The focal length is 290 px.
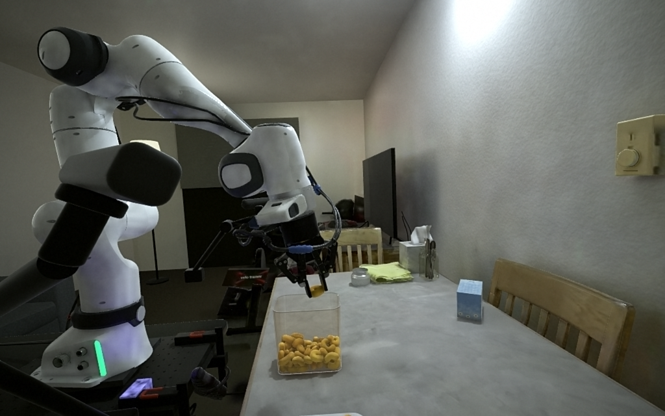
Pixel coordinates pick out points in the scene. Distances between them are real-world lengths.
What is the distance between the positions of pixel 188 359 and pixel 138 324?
0.504 feet

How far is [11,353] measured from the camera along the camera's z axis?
81.8cm

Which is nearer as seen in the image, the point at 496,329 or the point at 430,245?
the point at 496,329

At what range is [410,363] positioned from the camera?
0.672 meters

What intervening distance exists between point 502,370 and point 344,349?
36.2cm

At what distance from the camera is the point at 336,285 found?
121.8 centimetres

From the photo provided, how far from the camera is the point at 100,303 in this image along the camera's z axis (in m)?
0.613

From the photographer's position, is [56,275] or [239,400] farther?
[239,400]

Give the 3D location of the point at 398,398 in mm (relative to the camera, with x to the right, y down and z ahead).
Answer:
(130, 375, 565)

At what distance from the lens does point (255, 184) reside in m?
0.536

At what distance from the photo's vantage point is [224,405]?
61.85 inches

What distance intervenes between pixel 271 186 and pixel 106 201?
35.3cm

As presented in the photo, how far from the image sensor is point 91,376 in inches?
23.76

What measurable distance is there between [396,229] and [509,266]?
3.484 ft

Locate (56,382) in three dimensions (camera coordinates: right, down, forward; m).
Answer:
(-0.568, 0.358, 0.588)

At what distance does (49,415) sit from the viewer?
55.6cm

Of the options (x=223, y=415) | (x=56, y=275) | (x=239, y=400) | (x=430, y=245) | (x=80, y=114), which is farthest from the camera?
(x=239, y=400)
